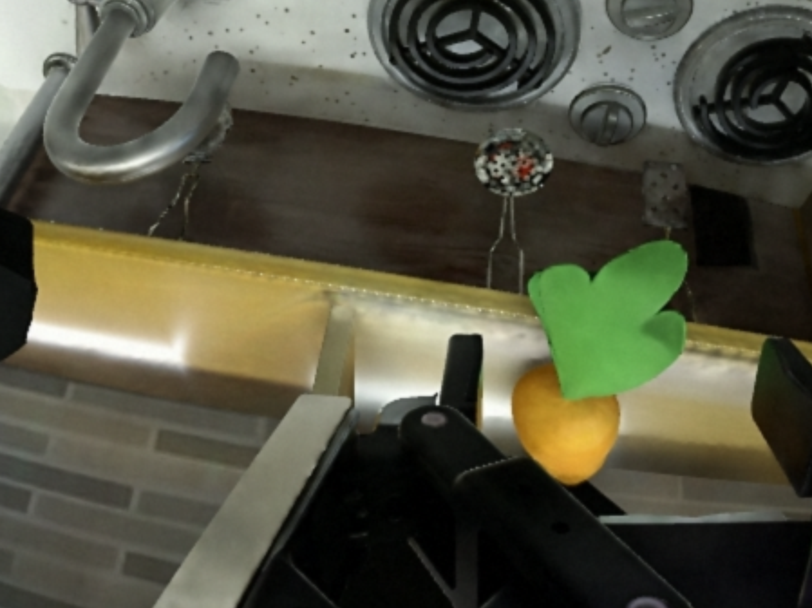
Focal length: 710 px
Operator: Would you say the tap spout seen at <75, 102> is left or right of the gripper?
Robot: Left
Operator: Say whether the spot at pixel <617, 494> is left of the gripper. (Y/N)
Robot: N
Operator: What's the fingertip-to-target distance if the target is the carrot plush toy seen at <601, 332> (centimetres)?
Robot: Around 5.3 centimetres
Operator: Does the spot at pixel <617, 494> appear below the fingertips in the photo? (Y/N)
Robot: Y
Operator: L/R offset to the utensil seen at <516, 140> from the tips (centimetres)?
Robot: Left by 2.1 centimetres
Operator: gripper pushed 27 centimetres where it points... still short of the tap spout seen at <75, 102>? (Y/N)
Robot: N
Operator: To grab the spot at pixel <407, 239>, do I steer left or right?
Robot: Left
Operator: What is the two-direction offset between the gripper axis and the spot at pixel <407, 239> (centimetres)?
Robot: Left by 9.0 centimetres, down by 5.4 centimetres
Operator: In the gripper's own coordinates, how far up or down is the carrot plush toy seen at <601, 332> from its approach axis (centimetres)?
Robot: Down by 1.6 centimetres
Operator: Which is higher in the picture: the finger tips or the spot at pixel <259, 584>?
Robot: The finger tips
